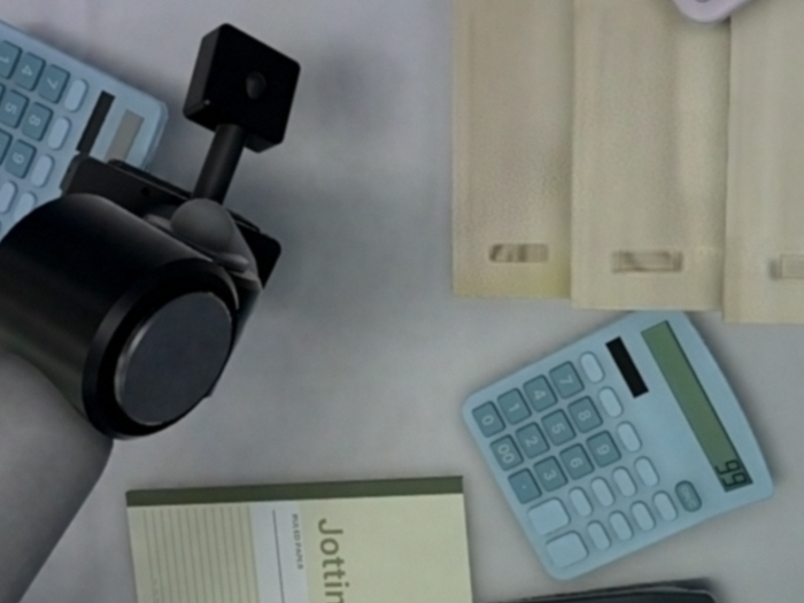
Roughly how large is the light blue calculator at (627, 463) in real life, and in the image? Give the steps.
Real size ~ 12.1 cm
Edge pixels: (568, 343), (665, 538)
Apparent size = sqrt((665 - 568)**2 + (538 - 343)**2) = 218 px
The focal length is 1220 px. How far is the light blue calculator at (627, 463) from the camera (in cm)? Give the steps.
Depth = focal length * real size / apparent size = 1220 * 12.1 / 218 = 67.7 cm
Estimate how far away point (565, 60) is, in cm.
61.5
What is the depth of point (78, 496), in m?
0.379
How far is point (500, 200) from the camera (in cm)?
63.1
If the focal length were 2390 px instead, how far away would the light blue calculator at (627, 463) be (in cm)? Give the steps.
Depth = focal length * real size / apparent size = 2390 * 12.1 / 218 = 132.7 cm
